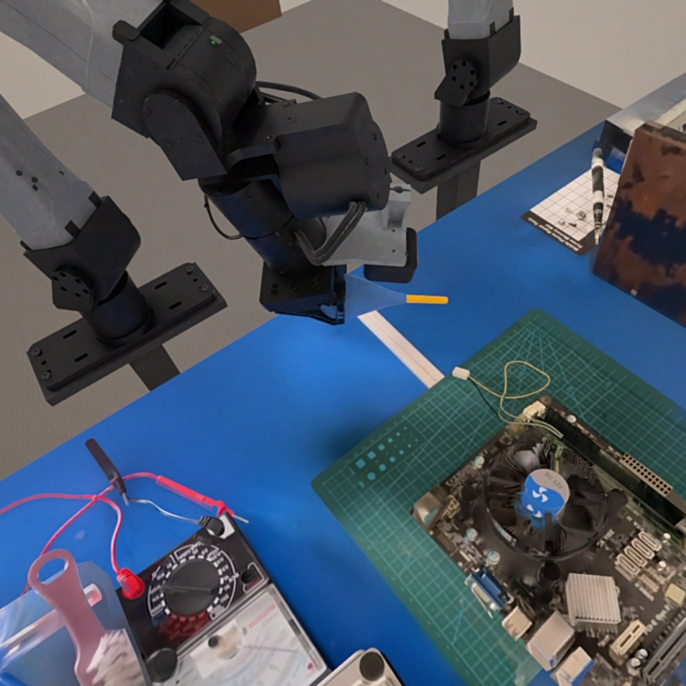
The z-distance from the camera to the black test probe near (114, 479) is 47.8 cm.
Looking through the camera, the pink brush near (92, 666) is about 36.9 cm away.
The white screw mat near (558, 214) has a depth from the camera of 63.6 cm.
The estimated depth of the precision screwdriver near (597, 195) from the camera is 62.9 cm.
